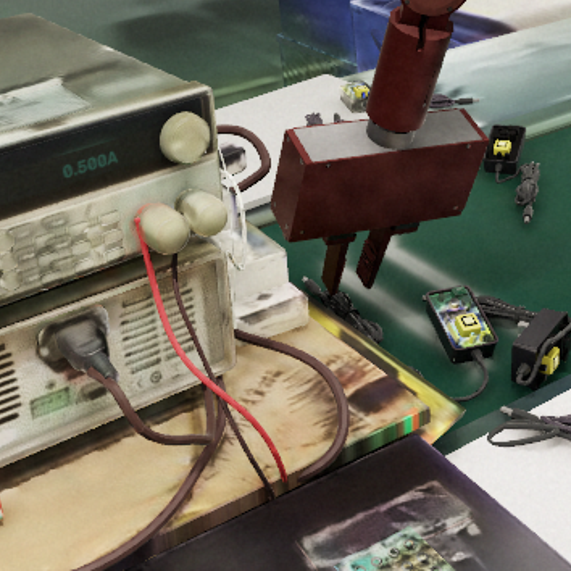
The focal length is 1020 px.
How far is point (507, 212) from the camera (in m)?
1.122
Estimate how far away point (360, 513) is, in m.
0.607
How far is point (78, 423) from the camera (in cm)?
64.6
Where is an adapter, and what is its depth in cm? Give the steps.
Location: (460, 329)
Opposite edges: (438, 335), (483, 312)
Span in the image = sqrt((483 - 438)**2 + (335 - 312)**2) = 51 px
Real span ~ 4.4 cm
Distance = focal length * real span / span in the image = 1020 * 4.4 / 51 = 88.0 cm
